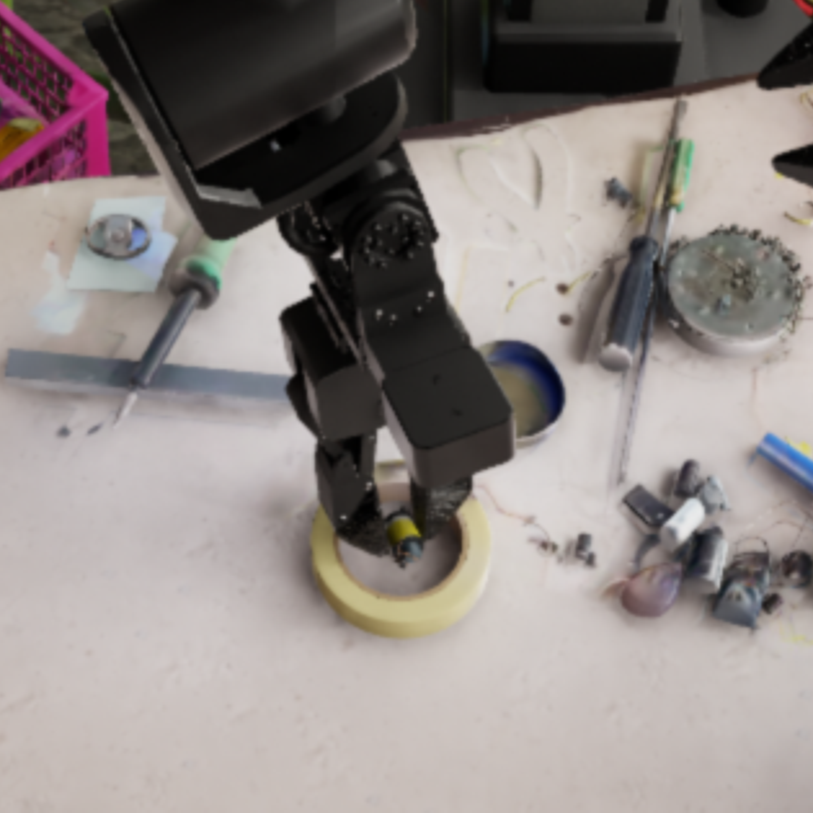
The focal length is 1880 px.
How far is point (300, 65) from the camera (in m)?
0.74
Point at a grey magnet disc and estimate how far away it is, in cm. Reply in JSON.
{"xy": [726, 280], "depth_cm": 109.0}
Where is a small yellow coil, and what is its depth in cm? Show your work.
Pixel: (403, 540)
Opposite edges: (392, 513), (413, 562)
Span in the image = sqrt((413 - 392)**2 + (562 - 513)**2) = 53 px
Physical span ~ 3.0 cm
Depth = focal length * physical span / span in the image = 1880 * 3.0 / 53 = 106.4 cm
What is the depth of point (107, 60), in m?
0.74
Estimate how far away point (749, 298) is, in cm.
108.3
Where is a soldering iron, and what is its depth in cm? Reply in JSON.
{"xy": [192, 287], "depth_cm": 110.5}
